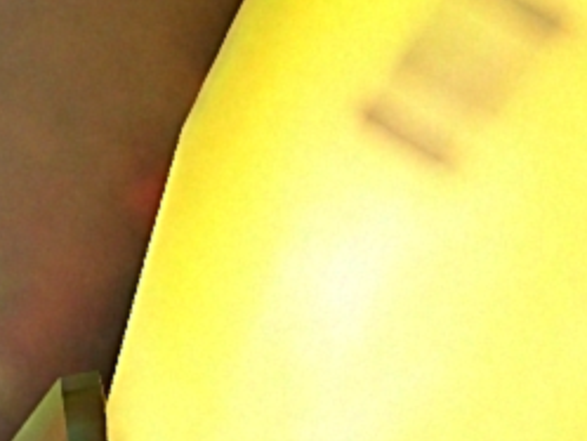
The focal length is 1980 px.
I want to know how far point (517, 206) is from the camera. Tell me briefly.
=> Close to 4.4 inches.
I want to know how far point (300, 225) is from the camera. Tell me briefly.
=> Close to 4.7 inches.
I want to know how far point (295, 135) is from the camera. Tell me briefly.
=> Close to 4.7 inches.
I want to know how far point (284, 142) is from the camera. Tell me briefly.
=> Close to 4.7 inches.
I want to know how far point (515, 326) is from the camera. Tell me briefly.
=> Close to 4.5 inches.
I want to know how far point (585, 81) is from the camera. Tell me briefly.
=> Close to 4.3 inches.
What distance separates point (102, 215) from the camera? Answer in a sentence.
=> The depth is 6.1 inches.
